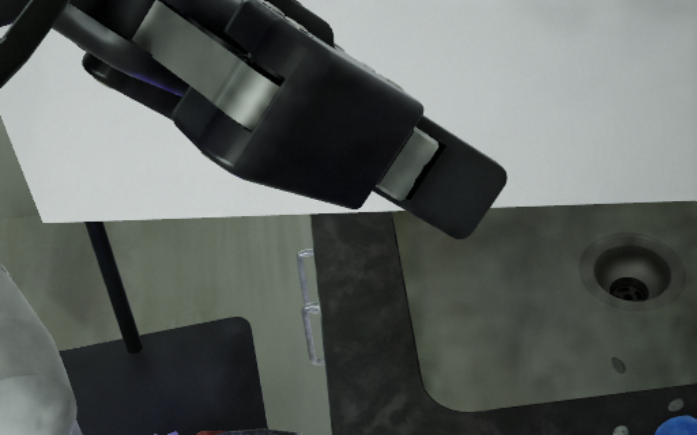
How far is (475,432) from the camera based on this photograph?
0.937 m

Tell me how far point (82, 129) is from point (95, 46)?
0.268 m

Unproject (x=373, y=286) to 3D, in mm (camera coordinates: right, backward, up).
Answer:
(25, -1066, -68)

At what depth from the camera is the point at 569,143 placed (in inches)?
17.75

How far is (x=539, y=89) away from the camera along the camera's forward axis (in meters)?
0.431

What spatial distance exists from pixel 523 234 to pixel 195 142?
1138 millimetres

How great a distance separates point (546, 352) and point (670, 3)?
0.811 metres

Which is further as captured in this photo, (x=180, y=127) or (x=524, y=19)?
(x=524, y=19)

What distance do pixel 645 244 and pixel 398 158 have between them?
109.0 cm

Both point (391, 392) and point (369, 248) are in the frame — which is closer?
point (391, 392)

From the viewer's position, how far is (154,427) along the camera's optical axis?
3.637 ft

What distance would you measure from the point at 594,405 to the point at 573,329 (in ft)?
0.830

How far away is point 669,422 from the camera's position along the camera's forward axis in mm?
907

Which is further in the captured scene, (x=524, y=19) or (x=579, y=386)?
(x=579, y=386)

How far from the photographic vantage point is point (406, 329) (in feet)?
3.360

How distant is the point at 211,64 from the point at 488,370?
3.294 ft

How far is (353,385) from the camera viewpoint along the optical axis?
3.225ft

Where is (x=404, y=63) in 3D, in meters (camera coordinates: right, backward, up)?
(0.022, -0.424, 0.061)

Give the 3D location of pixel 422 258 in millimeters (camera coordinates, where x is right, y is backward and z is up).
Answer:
(88, -1280, -49)

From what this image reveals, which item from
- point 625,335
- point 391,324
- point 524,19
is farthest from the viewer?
point 625,335

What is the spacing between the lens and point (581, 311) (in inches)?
47.74

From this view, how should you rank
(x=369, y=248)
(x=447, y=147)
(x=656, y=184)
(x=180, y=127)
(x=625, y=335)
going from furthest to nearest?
(x=625, y=335), (x=369, y=248), (x=656, y=184), (x=447, y=147), (x=180, y=127)

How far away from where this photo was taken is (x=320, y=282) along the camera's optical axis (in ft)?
3.527
